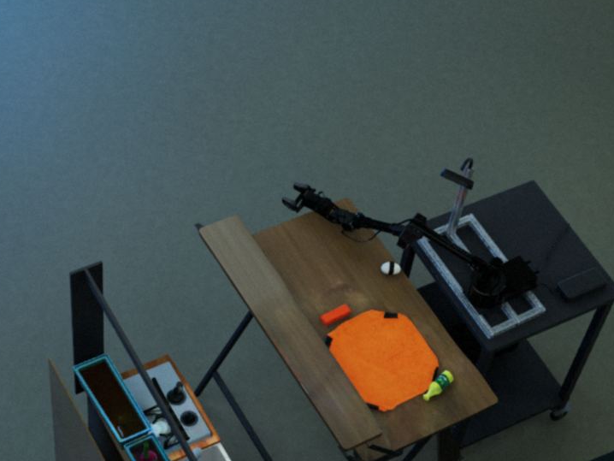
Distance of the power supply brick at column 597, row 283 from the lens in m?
Roughly 4.11 meters from the viewpoint.

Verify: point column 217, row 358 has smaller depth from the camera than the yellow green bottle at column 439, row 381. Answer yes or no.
no

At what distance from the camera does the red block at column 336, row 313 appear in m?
It's about 3.99 meters away.

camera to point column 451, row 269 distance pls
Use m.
Looks like 4.13 meters.

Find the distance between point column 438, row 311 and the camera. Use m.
The depth is 4.35 meters.

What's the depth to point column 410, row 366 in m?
Around 3.92 meters.

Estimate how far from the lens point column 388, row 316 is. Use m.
Around 4.01 meters.

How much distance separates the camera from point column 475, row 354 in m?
I'd estimate 4.56 meters.

